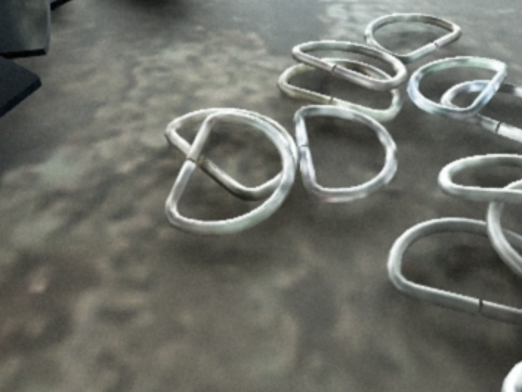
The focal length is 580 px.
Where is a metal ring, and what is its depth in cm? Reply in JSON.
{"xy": [368, 30], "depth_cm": 13.0}
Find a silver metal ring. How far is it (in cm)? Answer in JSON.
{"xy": [354, 77], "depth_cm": 10.9}
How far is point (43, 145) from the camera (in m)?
0.10
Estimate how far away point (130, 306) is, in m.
0.07
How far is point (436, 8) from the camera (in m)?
0.15
